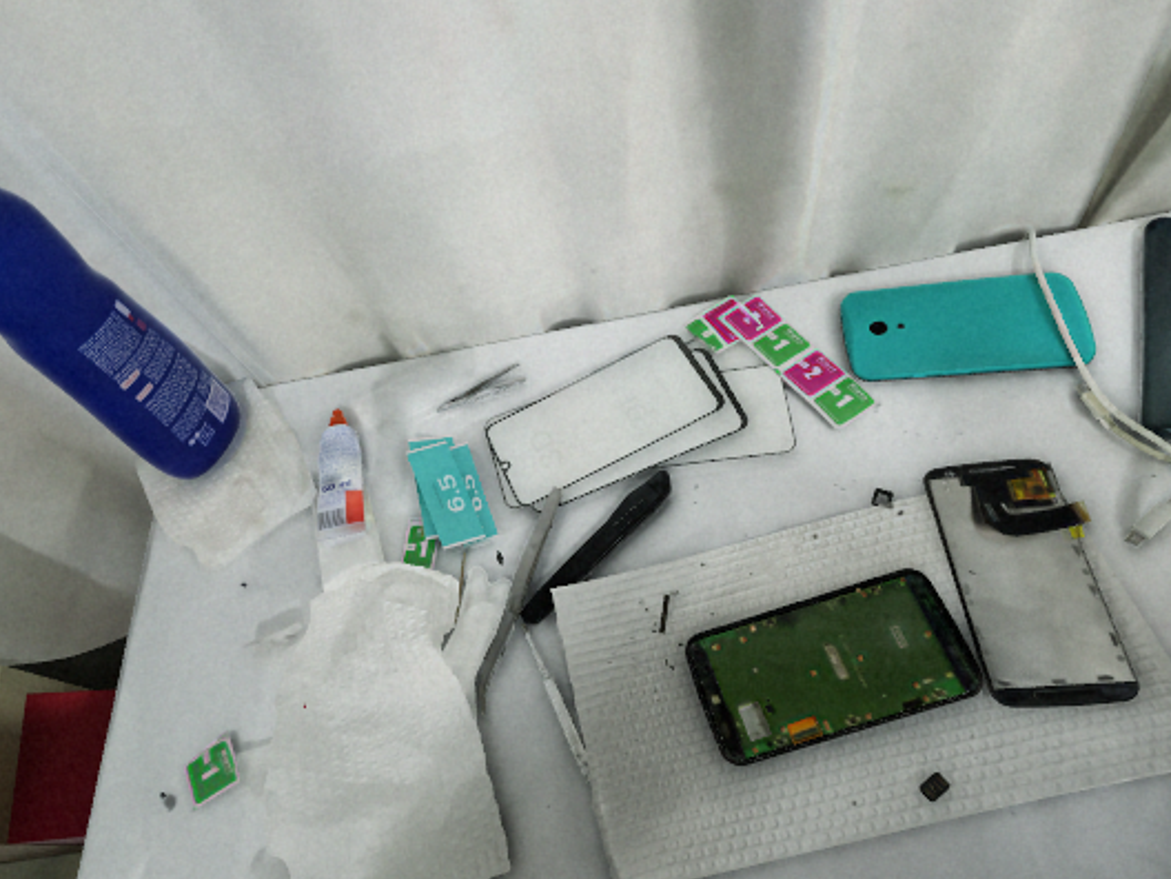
**Question:** Which one's nearer, the blue bottle at x=163, y=409 or the green circuit board at x=797, y=680?
**Answer:** The green circuit board

**Question:** Figure out whether the white paper towel at x=340, y=809 or the teal phone at x=886, y=342 is nearer the camera.
**Answer:** The white paper towel

**Question:** In the real world, how long is the green circuit board at x=797, y=680, in centimetres? A rough figure will do.
**Answer:** Approximately 13 centimetres

